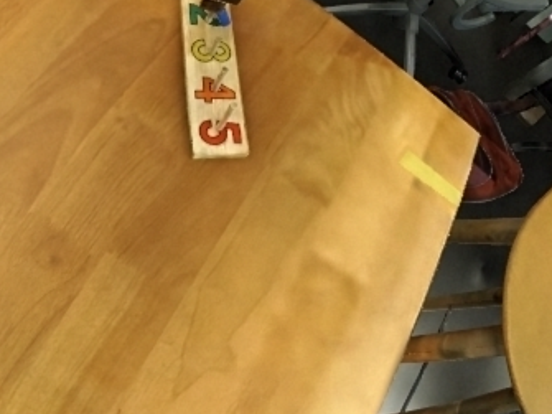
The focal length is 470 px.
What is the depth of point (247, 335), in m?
0.39
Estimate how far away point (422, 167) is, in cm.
54.7
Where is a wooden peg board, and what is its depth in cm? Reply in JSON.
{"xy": [211, 48], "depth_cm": 45.2}
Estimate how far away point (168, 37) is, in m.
0.46
